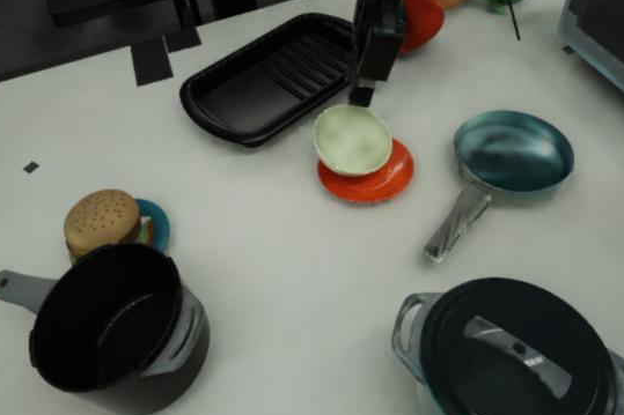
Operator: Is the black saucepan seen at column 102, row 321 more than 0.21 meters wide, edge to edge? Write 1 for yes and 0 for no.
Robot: 0
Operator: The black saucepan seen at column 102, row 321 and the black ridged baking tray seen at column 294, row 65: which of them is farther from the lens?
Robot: the black ridged baking tray
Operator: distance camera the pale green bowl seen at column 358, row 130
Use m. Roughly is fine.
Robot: 0.56 meters
